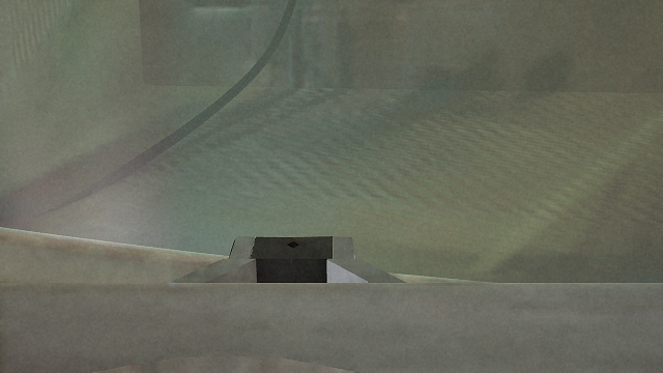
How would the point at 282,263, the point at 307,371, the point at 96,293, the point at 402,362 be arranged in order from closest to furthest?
the point at 307,371, the point at 402,362, the point at 96,293, the point at 282,263

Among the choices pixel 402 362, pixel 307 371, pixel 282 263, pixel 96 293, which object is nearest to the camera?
pixel 307 371

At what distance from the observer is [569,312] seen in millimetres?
132

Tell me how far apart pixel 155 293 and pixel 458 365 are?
0.055 meters

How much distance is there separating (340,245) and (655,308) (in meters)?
0.075

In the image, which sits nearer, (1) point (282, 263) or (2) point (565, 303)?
(2) point (565, 303)

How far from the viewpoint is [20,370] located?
11.5 centimetres

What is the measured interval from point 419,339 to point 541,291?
2.9cm

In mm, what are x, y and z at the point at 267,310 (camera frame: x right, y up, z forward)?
(-11, -21, 133)

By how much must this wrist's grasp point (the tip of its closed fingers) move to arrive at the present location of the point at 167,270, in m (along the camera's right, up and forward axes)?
(-0.051, -0.012, 0.088)

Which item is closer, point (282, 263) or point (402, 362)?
point (402, 362)

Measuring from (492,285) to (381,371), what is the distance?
37 mm

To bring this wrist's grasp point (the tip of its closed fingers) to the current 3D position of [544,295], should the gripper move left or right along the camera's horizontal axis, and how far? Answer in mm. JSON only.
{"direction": "right", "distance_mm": 46}

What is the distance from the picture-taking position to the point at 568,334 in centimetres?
12.5

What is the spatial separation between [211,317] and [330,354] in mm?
23

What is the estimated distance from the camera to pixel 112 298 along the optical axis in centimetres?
13.6

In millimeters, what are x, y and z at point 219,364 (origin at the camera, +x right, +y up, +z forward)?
(-9, -15, 66)

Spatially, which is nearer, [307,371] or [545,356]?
[307,371]

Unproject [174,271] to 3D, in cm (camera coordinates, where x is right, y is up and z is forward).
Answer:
(-5.7, -3.1, 28.6)

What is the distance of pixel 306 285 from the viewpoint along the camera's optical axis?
0.144 meters

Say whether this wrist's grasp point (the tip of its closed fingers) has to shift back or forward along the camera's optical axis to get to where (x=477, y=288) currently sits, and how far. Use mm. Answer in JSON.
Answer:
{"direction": "back", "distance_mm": 58}

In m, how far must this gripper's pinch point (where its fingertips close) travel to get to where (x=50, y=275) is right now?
0.144

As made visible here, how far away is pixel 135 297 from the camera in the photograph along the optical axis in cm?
13.7

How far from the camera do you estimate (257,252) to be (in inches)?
7.15

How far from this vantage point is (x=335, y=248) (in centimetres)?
18.4

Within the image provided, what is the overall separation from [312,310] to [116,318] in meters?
0.032

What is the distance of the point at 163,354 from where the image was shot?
4.69 inches
